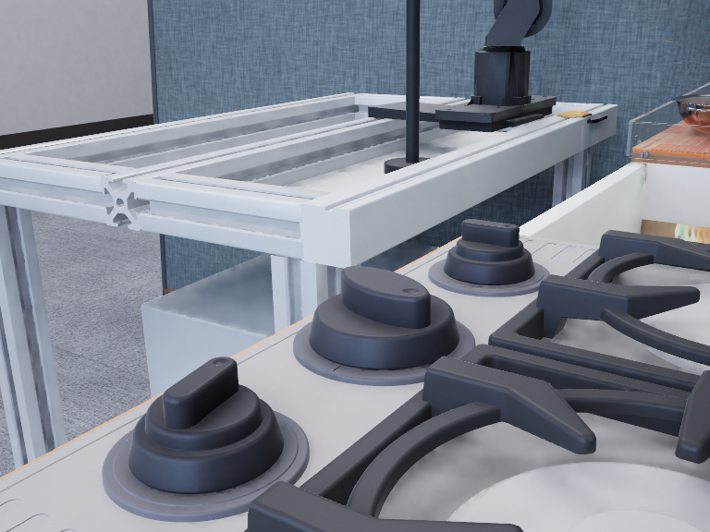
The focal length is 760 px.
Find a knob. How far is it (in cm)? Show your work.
Pixel: (183, 424)
Edge pixels: (141, 482), (261, 399)
Apparent size = √((261 - 141)² + (482 - 399)²) = 146 px
Actual size ≈ 3.2 cm
Depth = focal length · actual size / apparent size = 760 · 3.2 / 146 = 16.7 cm
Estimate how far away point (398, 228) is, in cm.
54.5
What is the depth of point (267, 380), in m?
0.224
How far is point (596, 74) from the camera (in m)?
1.136
